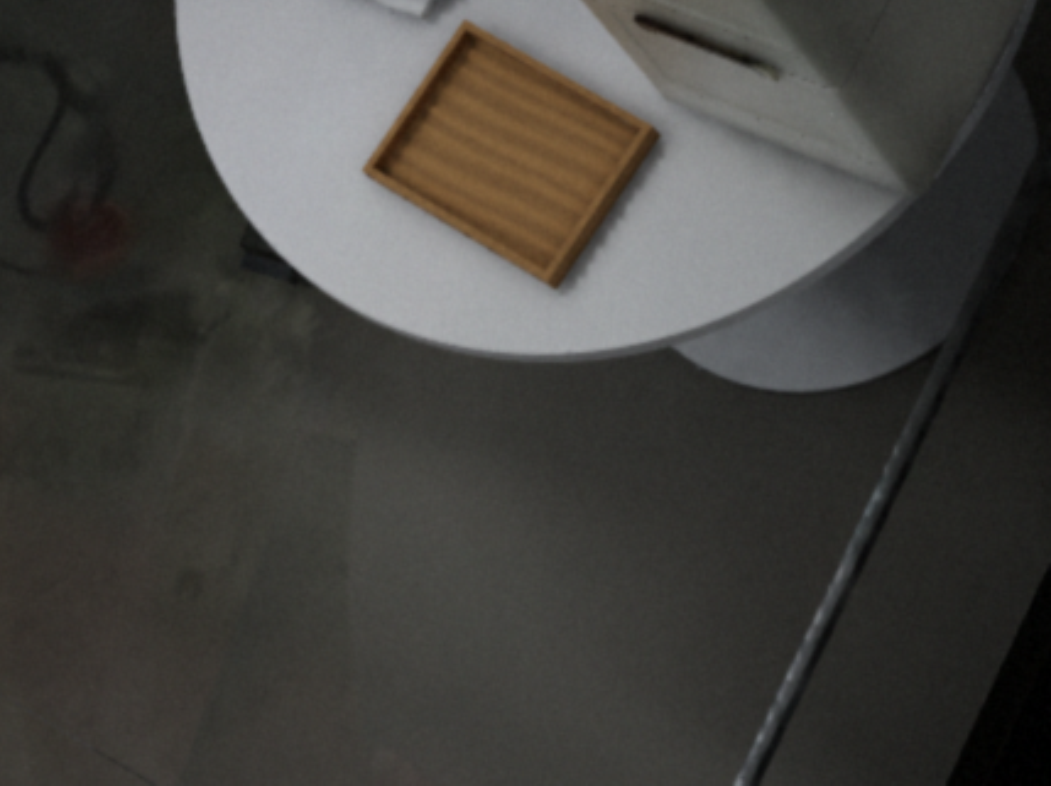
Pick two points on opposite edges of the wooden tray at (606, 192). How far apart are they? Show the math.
Physical size ≈ 16.3 cm
Edges: (553, 273), (648, 132)
Size in the image = √((648 − 553)² + (273 − 132)²) = 170 px
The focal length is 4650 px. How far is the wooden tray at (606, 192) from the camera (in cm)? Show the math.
Depth = focal length × physical size ÷ size in the image = 4650 × 16.3 ÷ 170 = 445.9 cm
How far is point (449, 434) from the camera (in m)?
5.277
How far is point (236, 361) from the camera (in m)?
5.414
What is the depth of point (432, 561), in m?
5.232
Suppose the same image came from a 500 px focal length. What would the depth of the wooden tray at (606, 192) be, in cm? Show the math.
Depth = focal length × physical size ÷ size in the image = 500 × 16.3 ÷ 170 = 47.9 cm
